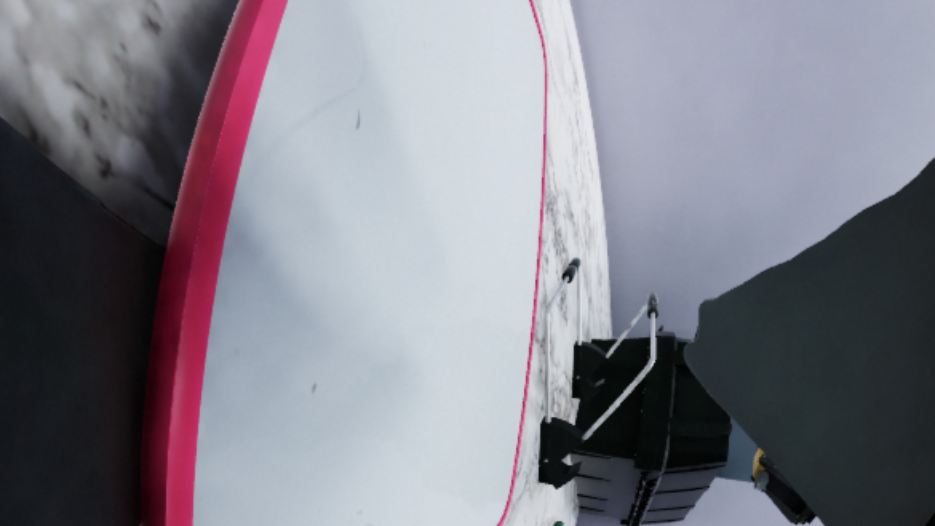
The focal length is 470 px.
sideways offset of the wire stand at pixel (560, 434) from fingertips:
Right 4.4 inches
vertical error from the gripper axis to the wire stand, wrist view:
Down 9.6 inches
forward gap from fingertips along the approach axis to the wire stand:
8.2 inches
